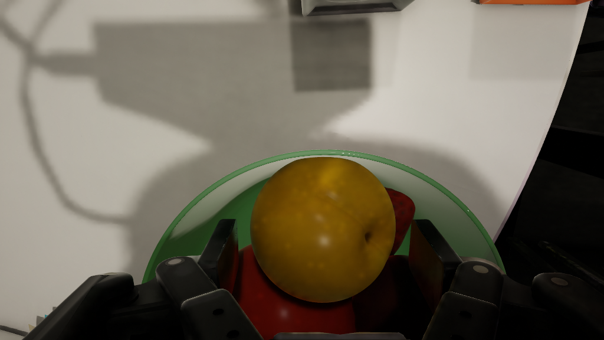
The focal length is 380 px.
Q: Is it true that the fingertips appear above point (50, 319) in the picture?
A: yes
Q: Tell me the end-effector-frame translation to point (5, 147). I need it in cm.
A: left 18.4, up 2.1 and forward 7.3
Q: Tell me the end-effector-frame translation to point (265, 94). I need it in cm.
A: left 2.9, up 5.1 and forward 7.3
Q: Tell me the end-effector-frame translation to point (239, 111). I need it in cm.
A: left 4.5, up 4.2 and forward 7.2
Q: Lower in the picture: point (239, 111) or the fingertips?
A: the fingertips
